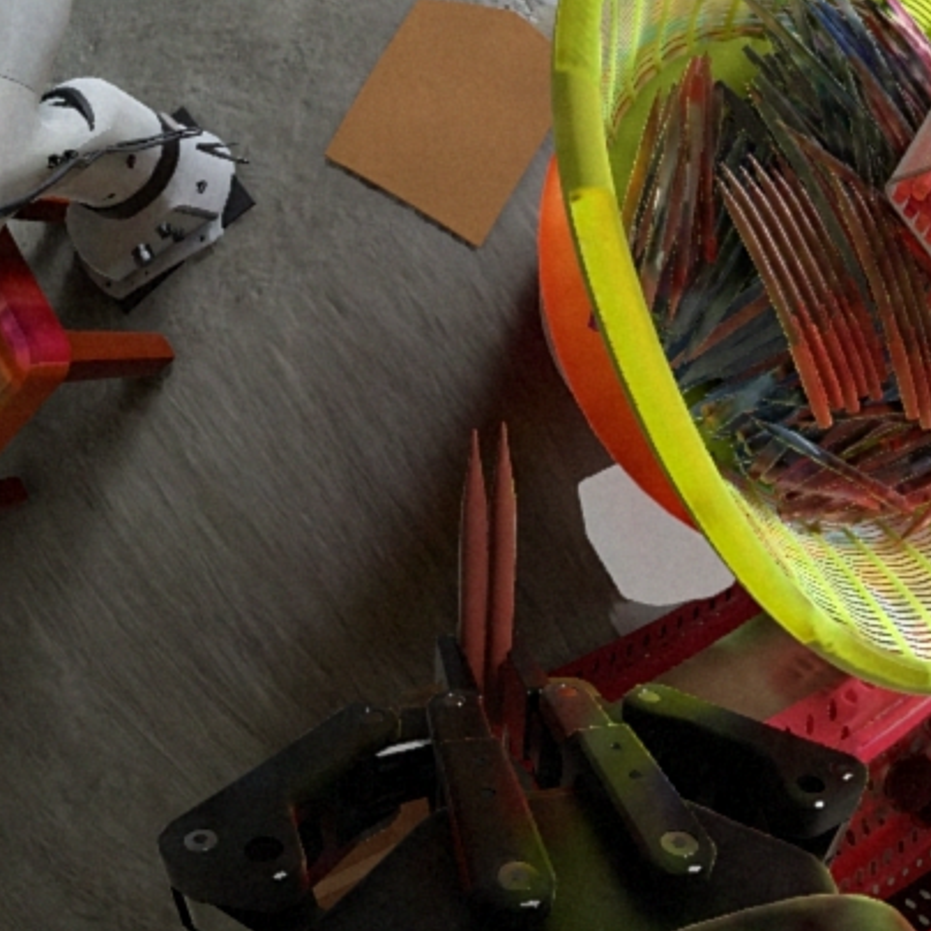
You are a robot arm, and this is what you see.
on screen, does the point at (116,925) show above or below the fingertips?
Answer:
In the photo, the point at (116,925) is below the fingertips.
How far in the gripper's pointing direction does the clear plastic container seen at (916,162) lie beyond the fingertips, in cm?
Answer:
Approximately 2.7 cm.
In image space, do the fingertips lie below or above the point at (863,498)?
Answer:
In the photo, the fingertips are below the point at (863,498).
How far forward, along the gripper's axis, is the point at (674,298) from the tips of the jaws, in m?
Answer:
I'd say 0.108 m.
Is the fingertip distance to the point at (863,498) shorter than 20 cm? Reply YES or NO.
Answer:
NO
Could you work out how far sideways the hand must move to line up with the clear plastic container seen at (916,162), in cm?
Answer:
22.7 cm right, more or less.
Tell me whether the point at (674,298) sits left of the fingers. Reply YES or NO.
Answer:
NO
